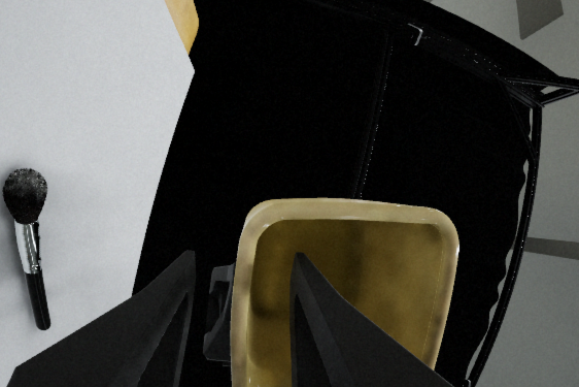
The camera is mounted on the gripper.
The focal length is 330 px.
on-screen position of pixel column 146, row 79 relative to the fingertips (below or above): Above.
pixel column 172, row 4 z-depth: 40.9 centimeters.
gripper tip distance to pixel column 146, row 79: 34.2 centimeters.
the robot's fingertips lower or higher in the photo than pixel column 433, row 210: Lower.
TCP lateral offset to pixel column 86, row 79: 14.9 centimeters to the left.
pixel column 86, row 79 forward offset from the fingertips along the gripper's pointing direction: 17.7 centimeters.
